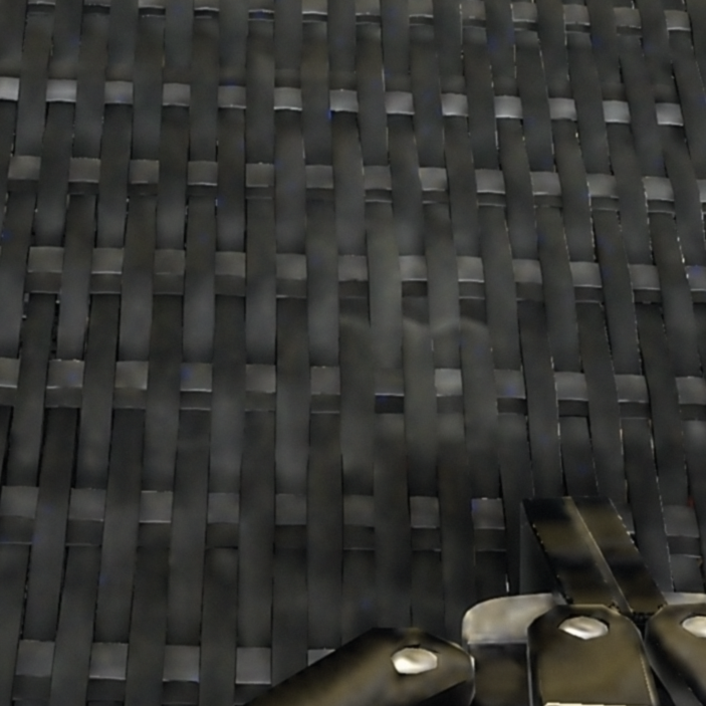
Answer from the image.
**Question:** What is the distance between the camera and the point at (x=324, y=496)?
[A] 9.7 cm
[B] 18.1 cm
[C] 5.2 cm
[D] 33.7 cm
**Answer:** [B]

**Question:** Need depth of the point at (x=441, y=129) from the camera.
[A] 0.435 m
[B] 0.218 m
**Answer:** [B]

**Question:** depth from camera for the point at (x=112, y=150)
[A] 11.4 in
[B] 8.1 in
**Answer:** [B]

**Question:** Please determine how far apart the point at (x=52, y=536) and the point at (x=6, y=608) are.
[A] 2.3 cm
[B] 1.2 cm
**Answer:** [B]

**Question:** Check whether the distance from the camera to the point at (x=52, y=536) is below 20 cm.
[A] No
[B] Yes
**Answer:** [B]

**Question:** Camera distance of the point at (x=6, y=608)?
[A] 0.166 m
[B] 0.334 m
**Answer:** [A]

